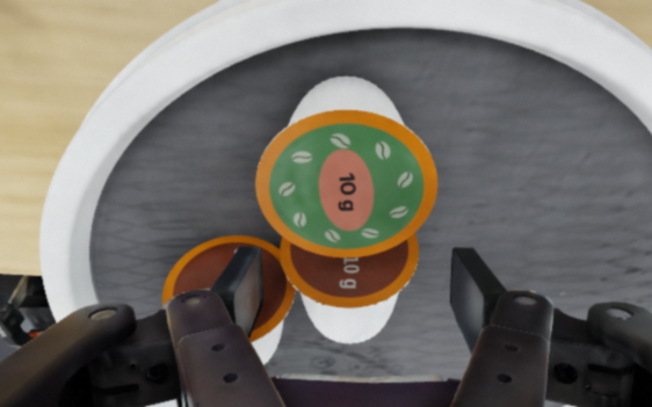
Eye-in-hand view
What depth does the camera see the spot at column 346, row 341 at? The spot at column 346, row 341 sits about 177 mm away.
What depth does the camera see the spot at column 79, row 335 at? The spot at column 79, row 335 sits about 91 mm away.
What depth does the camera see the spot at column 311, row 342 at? The spot at column 311, row 342 sits about 232 mm away.
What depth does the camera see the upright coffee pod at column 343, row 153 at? The upright coffee pod at column 343, row 153 sits about 113 mm away.
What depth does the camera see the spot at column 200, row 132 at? The spot at column 200, row 132 sits about 160 mm away.
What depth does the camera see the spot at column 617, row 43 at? The spot at column 617, row 43 sits about 124 mm away.
